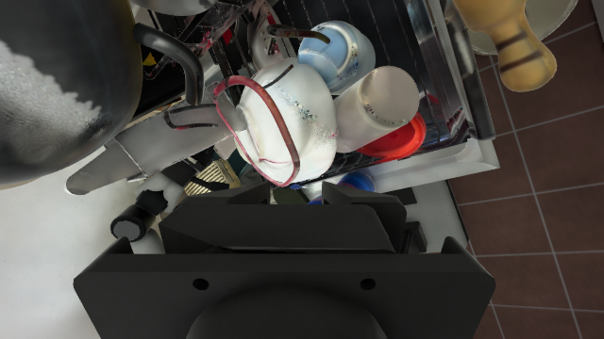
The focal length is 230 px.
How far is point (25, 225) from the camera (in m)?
0.486
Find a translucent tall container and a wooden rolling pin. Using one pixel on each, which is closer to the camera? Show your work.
Translucent tall container: pixel (399, 95), depth ~ 20.0 cm
Wooden rolling pin: pixel (528, 59), depth ~ 16.9 cm
Comparison: 16.9 < 20.0
Answer: wooden rolling pin
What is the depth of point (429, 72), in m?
0.264
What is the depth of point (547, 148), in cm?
96.0
